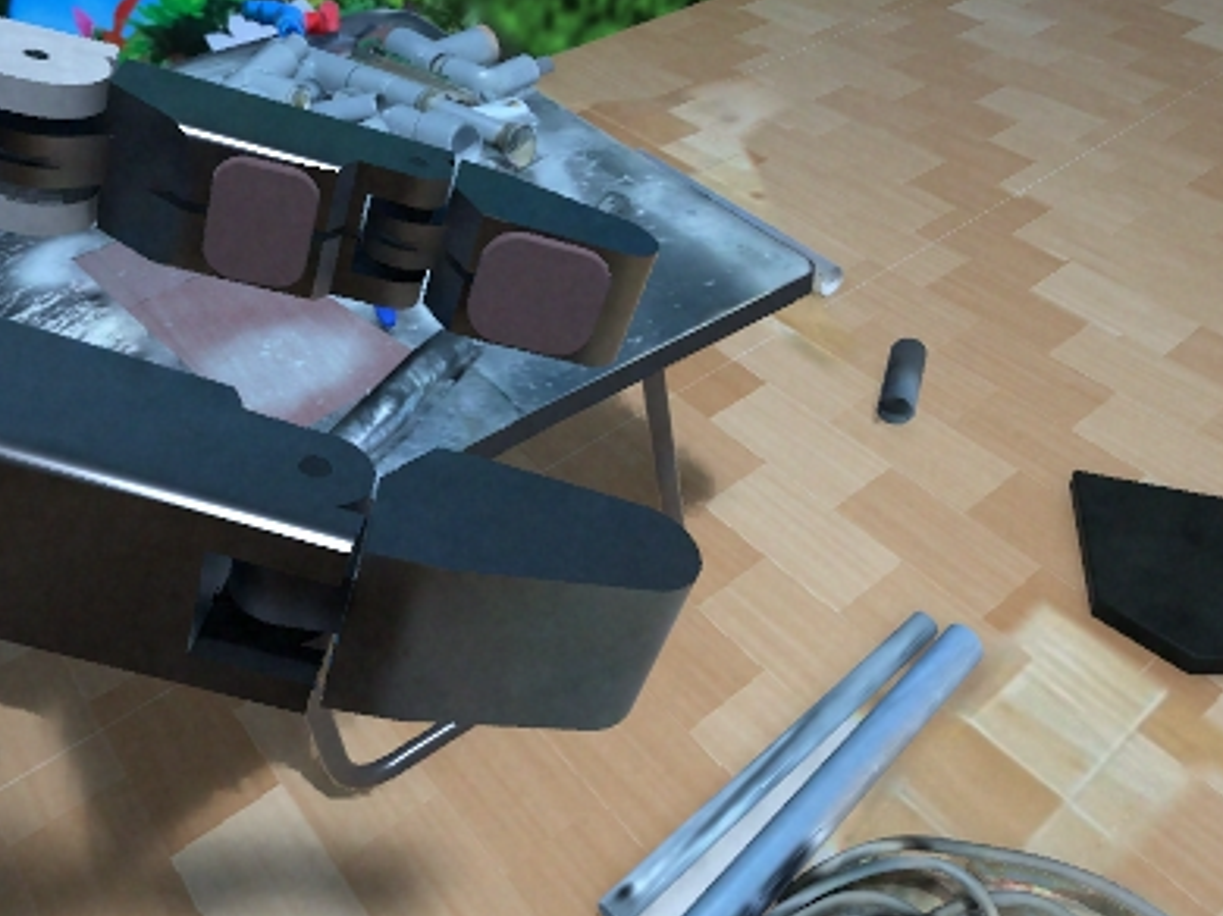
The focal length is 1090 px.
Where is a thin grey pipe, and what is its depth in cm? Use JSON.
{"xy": [729, 807], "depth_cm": 68.5}
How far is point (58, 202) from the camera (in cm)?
24.1
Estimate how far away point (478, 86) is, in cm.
80.5
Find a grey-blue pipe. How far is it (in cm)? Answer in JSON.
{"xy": [791, 836], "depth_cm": 66.1}
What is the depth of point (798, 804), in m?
0.678
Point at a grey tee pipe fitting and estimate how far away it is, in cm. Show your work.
Position in the image: (471, 45)
Opposite edges: (388, 51), (497, 46)
Span in pixels = √((497 - 388)² + (51 - 46)²) = 109 px
True span ≈ 8.4 cm
Distance = focal length · true span / span in pixels = 1090 · 8.4 / 109 = 84.0 cm
